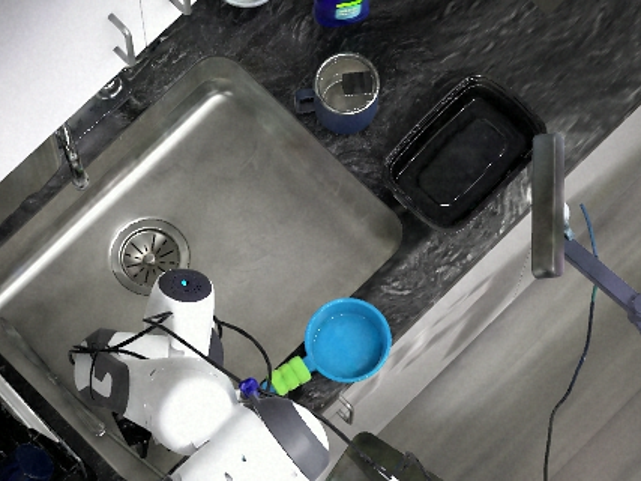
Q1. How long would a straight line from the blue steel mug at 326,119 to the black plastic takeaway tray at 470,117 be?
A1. 0.21 meters

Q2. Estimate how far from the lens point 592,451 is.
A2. 4.75 meters

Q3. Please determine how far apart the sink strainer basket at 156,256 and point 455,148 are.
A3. 0.48 meters

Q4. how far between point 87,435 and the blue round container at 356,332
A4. 0.42 meters

